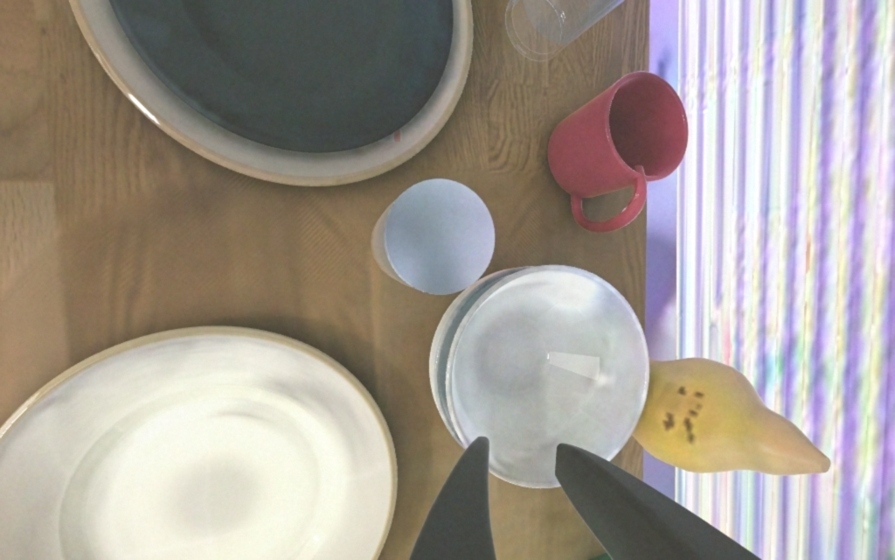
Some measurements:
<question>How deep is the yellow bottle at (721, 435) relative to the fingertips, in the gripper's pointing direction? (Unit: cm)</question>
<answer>8.5</answer>
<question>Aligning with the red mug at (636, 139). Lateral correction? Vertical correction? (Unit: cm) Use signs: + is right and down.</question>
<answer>(+14.2, -19.7)</answer>
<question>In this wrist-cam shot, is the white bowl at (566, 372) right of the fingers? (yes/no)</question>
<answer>Yes.</answer>
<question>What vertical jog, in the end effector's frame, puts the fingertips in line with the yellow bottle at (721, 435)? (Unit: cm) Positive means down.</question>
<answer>+2.8</answer>
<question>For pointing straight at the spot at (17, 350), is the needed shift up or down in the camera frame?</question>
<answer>up</answer>
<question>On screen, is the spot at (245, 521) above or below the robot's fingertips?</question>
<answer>Below.</answer>
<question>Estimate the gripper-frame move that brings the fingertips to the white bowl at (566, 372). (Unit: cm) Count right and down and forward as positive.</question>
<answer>(+7.1, +1.1, +17.3)</answer>
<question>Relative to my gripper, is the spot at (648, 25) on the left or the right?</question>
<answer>right</answer>
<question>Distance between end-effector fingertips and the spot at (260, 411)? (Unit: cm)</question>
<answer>21.9</answer>
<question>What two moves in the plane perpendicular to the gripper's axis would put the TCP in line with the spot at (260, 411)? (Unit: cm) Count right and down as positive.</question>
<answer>(-17.2, +3.0)</answer>
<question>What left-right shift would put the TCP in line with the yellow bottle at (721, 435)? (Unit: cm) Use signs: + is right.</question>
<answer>+13.8</answer>
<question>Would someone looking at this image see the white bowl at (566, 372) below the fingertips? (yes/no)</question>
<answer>No.</answer>
